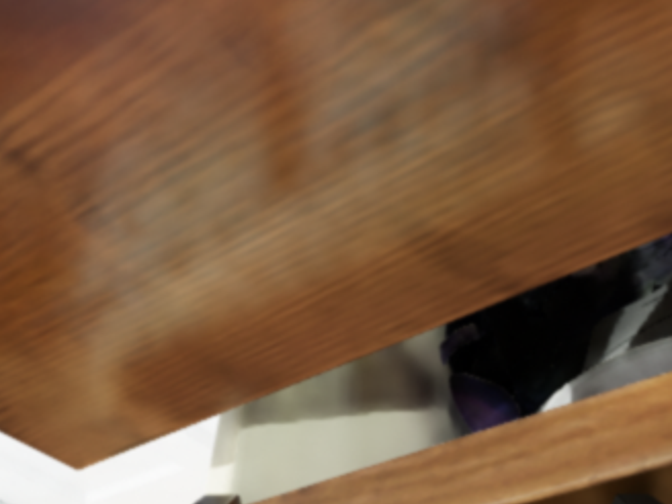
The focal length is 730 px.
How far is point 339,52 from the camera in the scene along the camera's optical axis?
4.24 inches

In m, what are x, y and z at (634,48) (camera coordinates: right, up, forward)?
(0.043, 0.029, 0.103)

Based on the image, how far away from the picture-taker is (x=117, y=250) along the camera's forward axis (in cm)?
13.9

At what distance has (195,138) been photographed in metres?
0.12

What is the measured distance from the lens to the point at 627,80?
0.11m

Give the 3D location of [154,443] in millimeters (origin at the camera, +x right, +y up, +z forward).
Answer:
(-328, -351, 1346)

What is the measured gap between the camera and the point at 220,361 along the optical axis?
16.2 centimetres

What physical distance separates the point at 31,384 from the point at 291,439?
0.08m

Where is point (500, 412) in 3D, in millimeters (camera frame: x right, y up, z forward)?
(71, -69, 303)

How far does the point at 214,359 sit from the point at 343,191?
56 millimetres

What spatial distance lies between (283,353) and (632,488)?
7.7 cm

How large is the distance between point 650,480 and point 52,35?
0.11m

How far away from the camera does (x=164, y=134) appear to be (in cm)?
12.0

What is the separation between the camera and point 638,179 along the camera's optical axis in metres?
0.12

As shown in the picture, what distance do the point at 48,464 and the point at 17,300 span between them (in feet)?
4.74

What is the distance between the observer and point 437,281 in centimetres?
14.0

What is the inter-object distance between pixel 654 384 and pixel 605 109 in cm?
4.5

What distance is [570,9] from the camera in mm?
100
